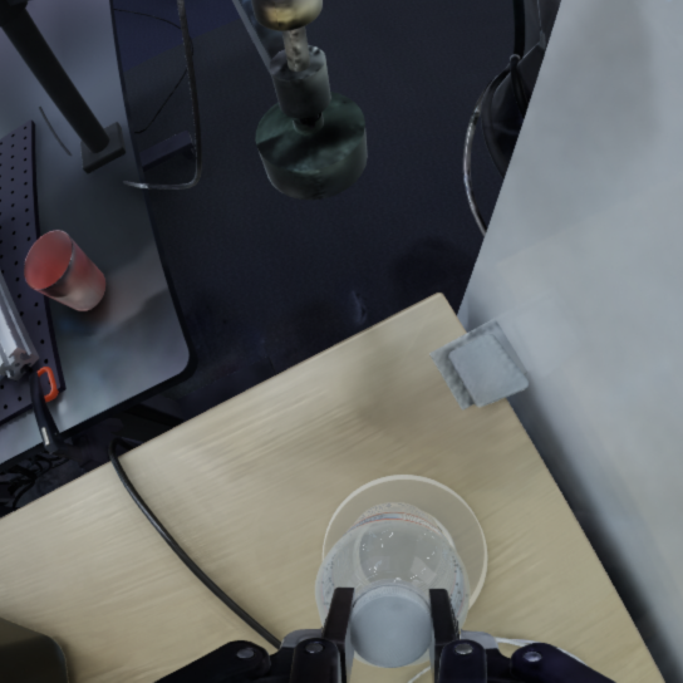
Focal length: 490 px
- Move the jaws to point at the black power cord: how far each way, in millimeters?
- 103 millimeters left; 143 millimeters down
- How far forward is the black power cord, measured from the fingertips along where the gripper points, in millimeters?
- 182 millimeters
